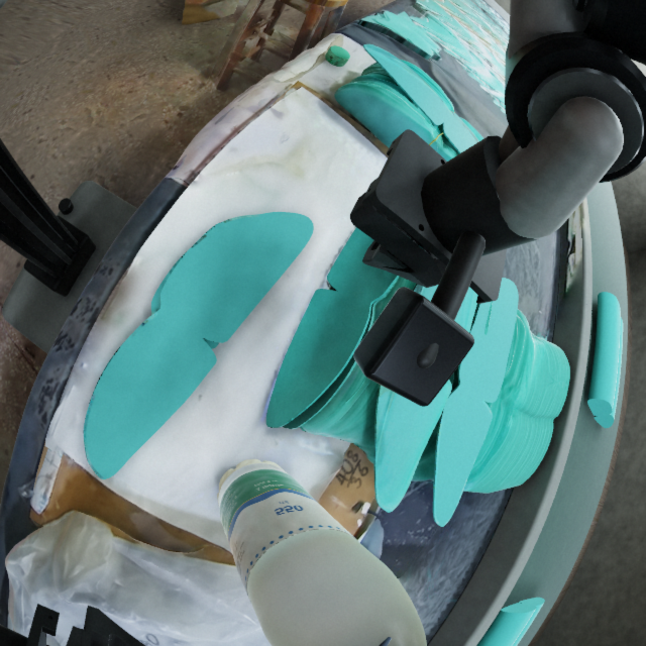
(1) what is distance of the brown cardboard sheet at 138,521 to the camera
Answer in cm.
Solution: 19.1
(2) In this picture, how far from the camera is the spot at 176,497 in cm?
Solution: 20.7
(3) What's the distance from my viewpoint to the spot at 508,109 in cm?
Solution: 7.6
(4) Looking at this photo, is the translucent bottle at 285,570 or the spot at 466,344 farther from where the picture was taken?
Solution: spot at 466,344
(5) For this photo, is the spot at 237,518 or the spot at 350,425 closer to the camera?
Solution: spot at 237,518
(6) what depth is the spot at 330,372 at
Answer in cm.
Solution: 23.4
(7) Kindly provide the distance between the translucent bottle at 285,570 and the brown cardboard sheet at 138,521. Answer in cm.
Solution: 17.7
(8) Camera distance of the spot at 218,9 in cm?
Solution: 98.0
